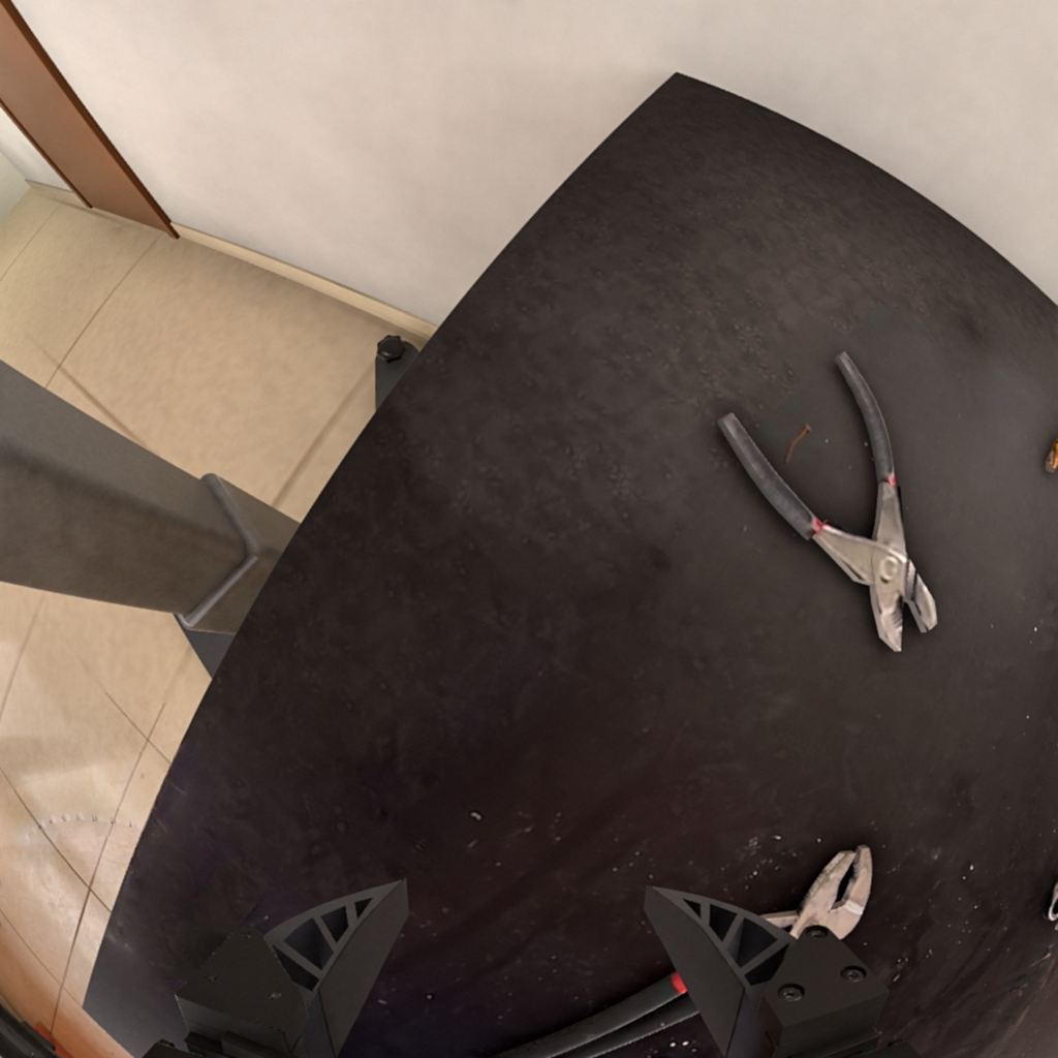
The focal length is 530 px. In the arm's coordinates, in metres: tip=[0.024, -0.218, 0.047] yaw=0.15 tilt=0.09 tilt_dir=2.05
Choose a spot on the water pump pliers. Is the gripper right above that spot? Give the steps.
Water pump pliers: pixel (595, 1036)
Where the gripper would land: (533, 828)
Gap right in the image ≈ 0.032 m
Gap up in the image ≈ -0.124 m
Image right, in the arm's axes = (cos(yaw), sin(yaw)) = (cos(0.15), sin(0.15)) = (0.989, 0.149)
Image up, in the arm's axes = (-sin(yaw), cos(yaw)) = (-0.149, 0.989)
Move = gap right × image right + gap up × image up = 0.032 × (0.989, 0.149) + (-0.124) × (-0.149, 0.989) = (0.050, -0.118) m
Target = tip + move = (0.024, -0.218) + (0.050, -0.118) = (0.074, -0.336) m
Length of the move = √(0.050² + (-0.118)²) = 0.128 m
Lined up (within 0.02 m)? 0.128 ≥ 0.02, so no
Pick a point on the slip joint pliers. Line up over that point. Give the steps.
Slip joint pliers: pixel (892, 572)
Where the gripper would land: (533, 828)
Gap right in the image ≈ 0.188 m
Gap up in the image ≈ 0.115 m
Image right, in the arm's axes = (cos(yaw), sin(yaw)) = (cos(0.15), sin(0.15)) = (0.989, 0.149)
Image up, in the arm's axes = (-sin(yaw), cos(yaw)) = (-0.149, 0.989)
Move = gap right × image right + gap up × image up = 0.188 × (0.989, 0.149) + 0.115 × (-0.149, 0.989) = (0.169, 0.142) m
Target = tip + move = (0.024, -0.218) + (0.169, 0.142) = (0.193, -0.076) m
Length of the move = √(0.169² + 0.142²) = 0.221 m
Lined up to begin with (within 0.02 m)? 0.221 ≥ 0.02, so no
